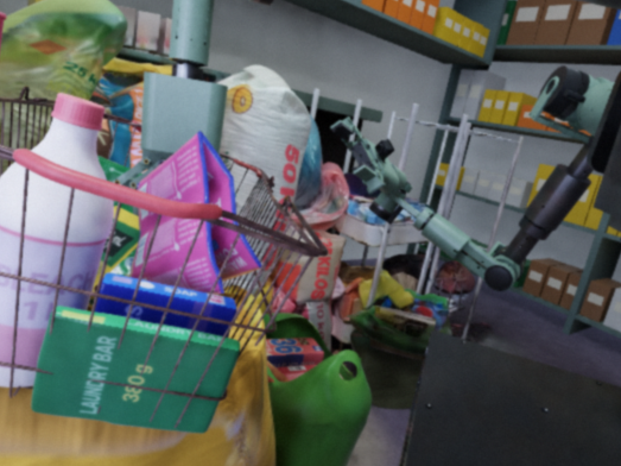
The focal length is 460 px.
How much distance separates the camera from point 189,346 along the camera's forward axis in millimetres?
370

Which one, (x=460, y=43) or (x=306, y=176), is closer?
(x=306, y=176)

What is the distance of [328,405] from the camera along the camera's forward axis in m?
0.76

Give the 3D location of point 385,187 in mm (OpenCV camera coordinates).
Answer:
(150, -91, 907)

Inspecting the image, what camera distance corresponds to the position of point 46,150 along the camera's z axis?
368 mm

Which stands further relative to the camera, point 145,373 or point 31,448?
point 31,448

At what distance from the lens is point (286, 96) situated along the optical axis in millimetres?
1052

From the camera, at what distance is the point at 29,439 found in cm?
40.9

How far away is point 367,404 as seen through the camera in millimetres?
795

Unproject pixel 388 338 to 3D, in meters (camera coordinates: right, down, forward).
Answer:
(0.200, 0.267, 1.151)

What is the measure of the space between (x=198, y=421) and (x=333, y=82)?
1897mm

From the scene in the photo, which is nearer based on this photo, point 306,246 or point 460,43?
point 306,246

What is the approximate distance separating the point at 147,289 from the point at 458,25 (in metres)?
2.11

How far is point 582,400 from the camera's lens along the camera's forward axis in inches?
27.29

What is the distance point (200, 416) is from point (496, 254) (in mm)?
822

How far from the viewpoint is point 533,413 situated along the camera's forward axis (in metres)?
0.63

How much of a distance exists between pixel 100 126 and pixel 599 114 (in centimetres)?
71.4

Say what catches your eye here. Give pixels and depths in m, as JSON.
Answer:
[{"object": "wire basket", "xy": [112, 191], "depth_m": 0.282}, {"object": "green box", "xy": [87, 361], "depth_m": 0.362}, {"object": "translucent pink plastic bag", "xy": [329, 191], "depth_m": 1.371}]
